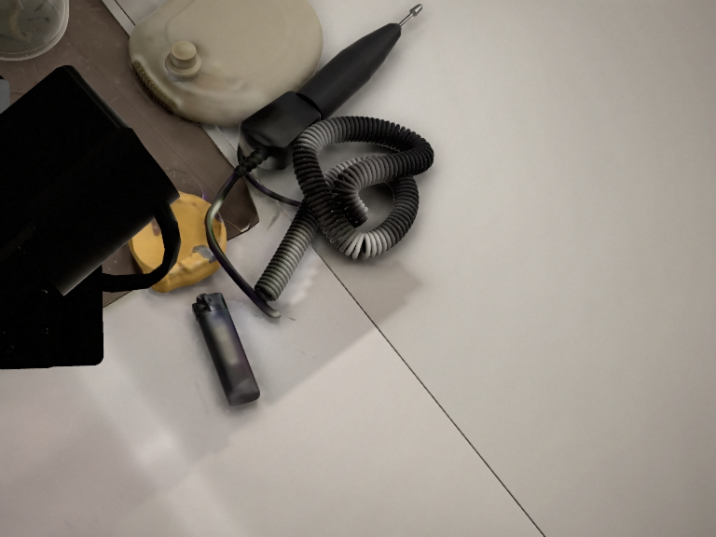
To grasp the black lighter, the gripper must open about 2cm.
From the lens, the black handpiece is about 99cm away.
